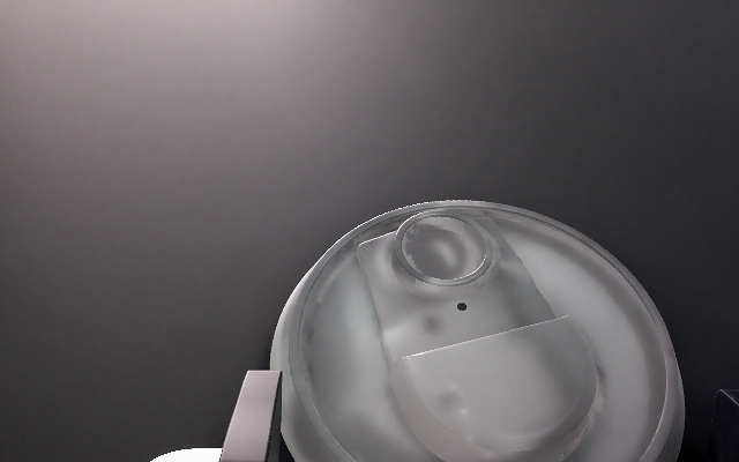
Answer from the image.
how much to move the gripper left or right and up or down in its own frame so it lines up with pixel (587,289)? Move 2.8 cm right and 1.6 cm up.
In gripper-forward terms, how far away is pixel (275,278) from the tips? About 4.6 cm.
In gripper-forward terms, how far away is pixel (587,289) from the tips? About 2.0 cm.
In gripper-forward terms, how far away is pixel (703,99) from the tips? About 12.0 cm.
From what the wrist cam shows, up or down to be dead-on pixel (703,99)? Go up to aim at pixel (703,99).
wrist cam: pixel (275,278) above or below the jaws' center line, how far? About 1.2 cm up.
